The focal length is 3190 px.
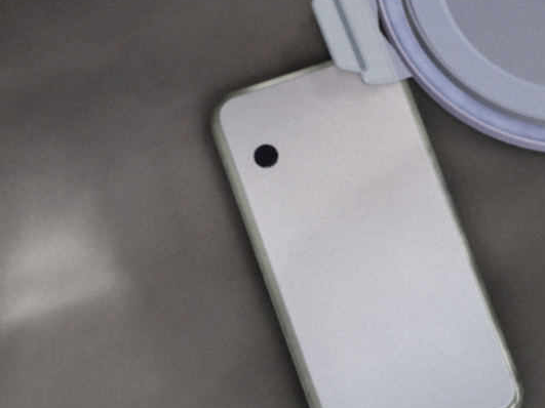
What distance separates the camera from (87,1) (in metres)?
1.199

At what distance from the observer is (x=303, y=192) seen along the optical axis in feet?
3.811

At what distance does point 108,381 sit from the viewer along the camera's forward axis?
45.37 inches

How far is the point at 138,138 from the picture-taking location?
3.877ft

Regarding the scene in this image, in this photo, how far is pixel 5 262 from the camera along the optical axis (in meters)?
1.167

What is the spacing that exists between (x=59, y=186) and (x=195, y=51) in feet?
0.238

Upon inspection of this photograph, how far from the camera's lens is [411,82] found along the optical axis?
118.7 centimetres

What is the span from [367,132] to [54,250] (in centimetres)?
12.2

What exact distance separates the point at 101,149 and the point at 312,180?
81 millimetres

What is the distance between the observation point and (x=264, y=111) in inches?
46.14

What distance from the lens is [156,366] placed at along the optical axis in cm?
115.4

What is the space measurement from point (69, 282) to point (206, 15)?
0.115m

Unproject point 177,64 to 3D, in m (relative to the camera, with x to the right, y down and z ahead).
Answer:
(-0.036, -0.052, 1.191)

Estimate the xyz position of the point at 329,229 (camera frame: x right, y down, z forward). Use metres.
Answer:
(0.021, 0.009, 1.157)
